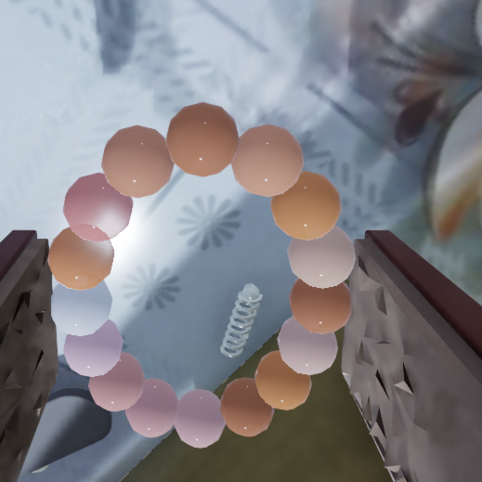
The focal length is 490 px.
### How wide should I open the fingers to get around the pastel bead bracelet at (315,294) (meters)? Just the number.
0.041

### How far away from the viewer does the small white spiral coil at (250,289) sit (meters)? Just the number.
0.124

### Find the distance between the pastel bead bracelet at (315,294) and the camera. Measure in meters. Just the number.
0.068

